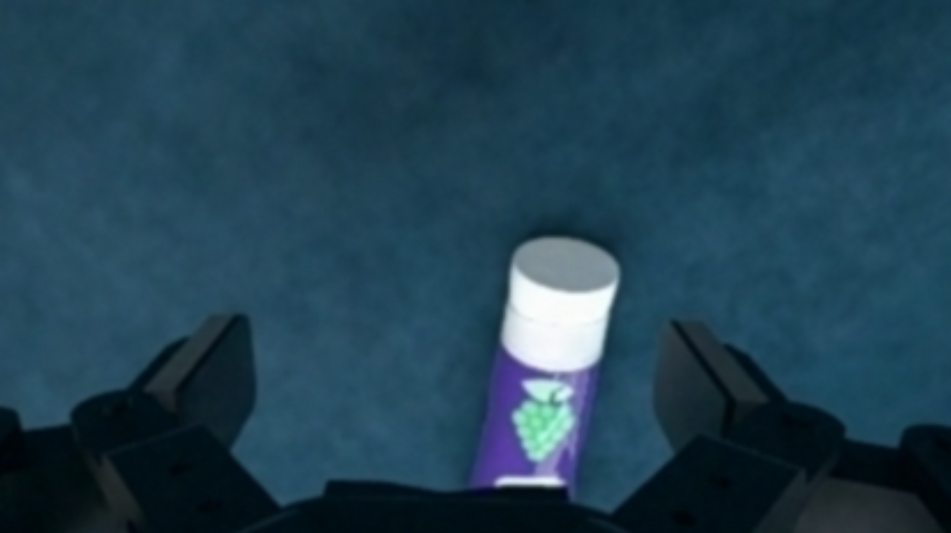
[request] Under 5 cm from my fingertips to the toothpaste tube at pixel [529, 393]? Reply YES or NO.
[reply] NO
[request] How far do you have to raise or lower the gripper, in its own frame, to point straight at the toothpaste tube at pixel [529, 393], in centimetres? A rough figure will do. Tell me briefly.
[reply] Move the gripper 5 cm down.
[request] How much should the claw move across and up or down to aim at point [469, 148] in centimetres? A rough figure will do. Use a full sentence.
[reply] The sideways and vertical offset from the gripper's axis to point [469, 148] is 0 cm right and 3 cm up.
